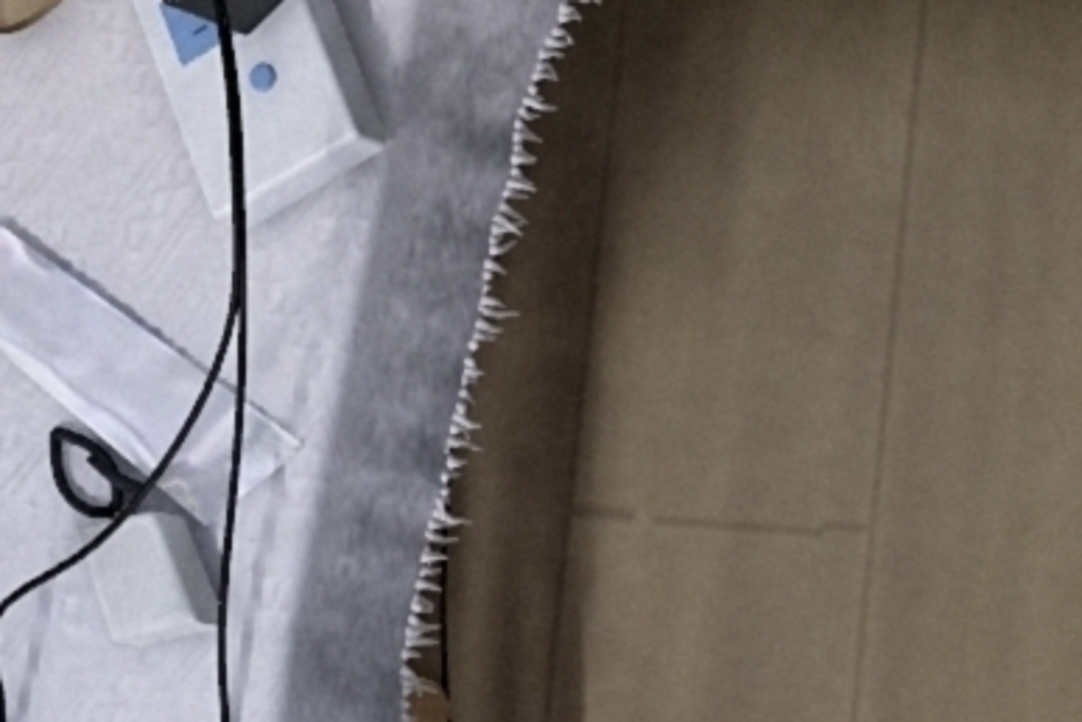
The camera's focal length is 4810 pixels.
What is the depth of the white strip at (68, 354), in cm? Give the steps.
Actual span ~ 4.6 cm
Endpoints: (44, 388), (106, 302)
Span in pixels = sqrt((106 - 44)**2 + (388 - 302)**2) = 106 px
Distance = focal length * actual span / span in pixels = 4810 * 4.6 / 106 = 208.7 cm
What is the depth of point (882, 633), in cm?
261.3
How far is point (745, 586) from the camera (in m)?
2.659
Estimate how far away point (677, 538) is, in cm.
268.5
